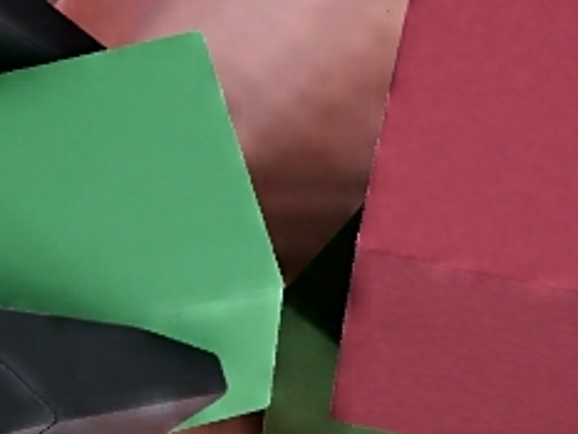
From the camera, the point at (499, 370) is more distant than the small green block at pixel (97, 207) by 7cm.
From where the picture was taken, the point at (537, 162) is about 35cm away.
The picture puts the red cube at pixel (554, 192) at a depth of 34cm.
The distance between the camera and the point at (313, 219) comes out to 45cm.
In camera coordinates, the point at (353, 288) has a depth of 35cm.
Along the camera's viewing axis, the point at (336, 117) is 46cm out.
